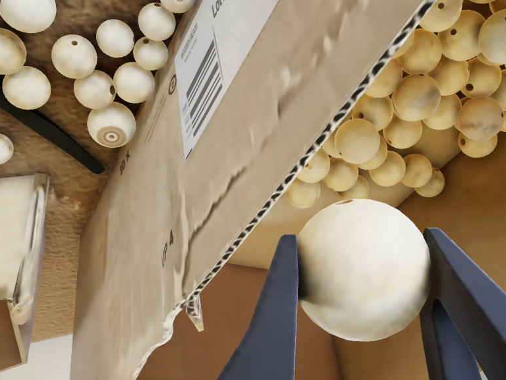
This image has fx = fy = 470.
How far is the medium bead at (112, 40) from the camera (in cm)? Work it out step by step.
Actual size ≈ 2.0 cm
Edge pixels: (102, 51), (128, 25)
Size in the image = √((128 - 102)² + (51 - 25)²) = 37 px
Distance = focal length · actual size / size in the image = 470 · 2.0 / 37 = 25.4 cm
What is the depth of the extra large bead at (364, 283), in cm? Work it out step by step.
Actual size ≈ 2.9 cm
Edge pixels: (364, 199), (364, 341)
Size in the image = 341 - 199 = 142 px
Distance = focal length · actual size / size in the image = 470 · 2.9 / 142 = 9.6 cm
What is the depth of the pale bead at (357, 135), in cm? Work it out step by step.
Actual size ≈ 2.9 cm
Edge pixels: (357, 118), (357, 163)
Size in the image = 163 - 118 = 45 px
Distance = focal length · actual size / size in the image = 470 · 2.9 / 45 = 30.3 cm
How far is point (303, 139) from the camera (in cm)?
13.3
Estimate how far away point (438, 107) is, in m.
0.33
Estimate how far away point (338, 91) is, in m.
0.12
